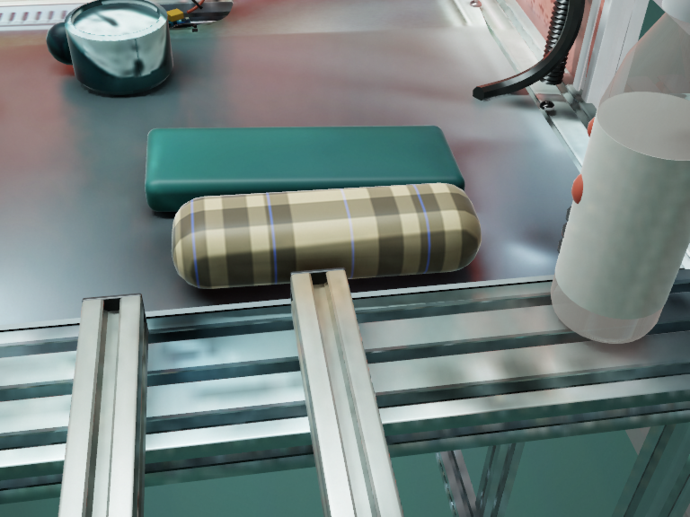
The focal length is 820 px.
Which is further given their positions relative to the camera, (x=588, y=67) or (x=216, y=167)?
(x=588, y=67)

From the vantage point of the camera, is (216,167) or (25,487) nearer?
(25,487)

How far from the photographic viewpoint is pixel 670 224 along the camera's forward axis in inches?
15.23

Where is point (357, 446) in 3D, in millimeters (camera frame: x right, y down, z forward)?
(5, 84, 368)

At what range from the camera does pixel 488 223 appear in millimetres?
519

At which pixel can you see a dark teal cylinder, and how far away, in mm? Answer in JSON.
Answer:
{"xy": [122, 51], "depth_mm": 599}

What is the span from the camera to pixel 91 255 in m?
0.486

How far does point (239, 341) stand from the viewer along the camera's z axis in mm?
443

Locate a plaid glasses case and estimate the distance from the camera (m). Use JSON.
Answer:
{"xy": [260, 248], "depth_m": 0.442}

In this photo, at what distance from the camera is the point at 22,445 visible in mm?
400

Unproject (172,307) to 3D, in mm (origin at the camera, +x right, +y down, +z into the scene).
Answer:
(-95, 27, 455)

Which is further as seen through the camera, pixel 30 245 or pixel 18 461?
pixel 30 245

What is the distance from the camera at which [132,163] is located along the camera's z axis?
1.831 ft

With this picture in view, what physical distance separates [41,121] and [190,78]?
119 mm

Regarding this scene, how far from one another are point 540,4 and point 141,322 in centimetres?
49.1

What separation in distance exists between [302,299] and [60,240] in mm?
168

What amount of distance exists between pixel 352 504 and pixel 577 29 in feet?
1.371

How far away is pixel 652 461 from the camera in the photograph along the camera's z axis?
0.546 meters

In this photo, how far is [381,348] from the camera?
0.442 meters
